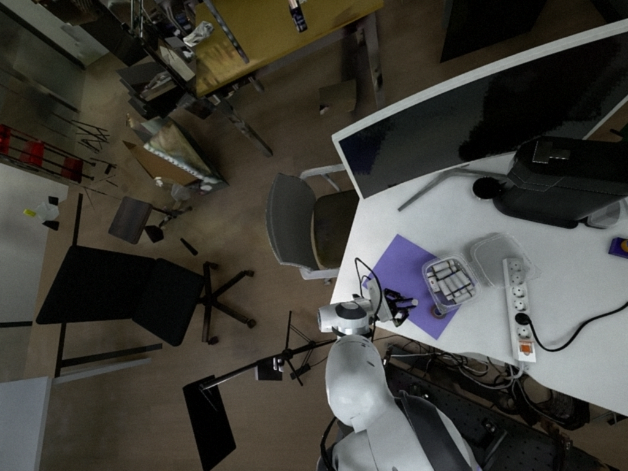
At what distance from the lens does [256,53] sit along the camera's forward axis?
58.61 inches

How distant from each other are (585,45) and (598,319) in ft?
2.52

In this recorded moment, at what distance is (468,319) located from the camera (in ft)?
2.91

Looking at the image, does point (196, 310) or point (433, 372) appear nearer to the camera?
point (433, 372)

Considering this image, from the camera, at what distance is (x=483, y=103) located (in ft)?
2.09

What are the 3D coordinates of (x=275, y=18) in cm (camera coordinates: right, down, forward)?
(-22.9, -129.4, 150.7)

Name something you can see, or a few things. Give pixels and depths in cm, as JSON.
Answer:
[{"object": "large monitor", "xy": [568, 99], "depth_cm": 64.4}, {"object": "black power cable", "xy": [568, 343], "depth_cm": 76.2}, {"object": "white power strip", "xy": [517, 297], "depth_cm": 82.1}, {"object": "black coffee machine", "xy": [565, 175], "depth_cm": 64.7}, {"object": "office chair", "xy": [140, 295], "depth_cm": 171.9}]

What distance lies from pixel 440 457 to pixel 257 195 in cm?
215.2

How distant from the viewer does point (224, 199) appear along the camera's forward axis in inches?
93.54

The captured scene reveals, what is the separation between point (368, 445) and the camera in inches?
13.57

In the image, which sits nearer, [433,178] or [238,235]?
[433,178]

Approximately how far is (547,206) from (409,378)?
2.378 ft

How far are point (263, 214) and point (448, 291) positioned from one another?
63.84 inches

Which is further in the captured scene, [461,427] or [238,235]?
[238,235]

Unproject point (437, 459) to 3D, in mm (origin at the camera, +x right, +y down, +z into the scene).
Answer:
(150, 272, 307)

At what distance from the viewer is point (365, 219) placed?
3.609ft

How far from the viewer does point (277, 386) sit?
1.79m

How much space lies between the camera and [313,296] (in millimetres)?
1860
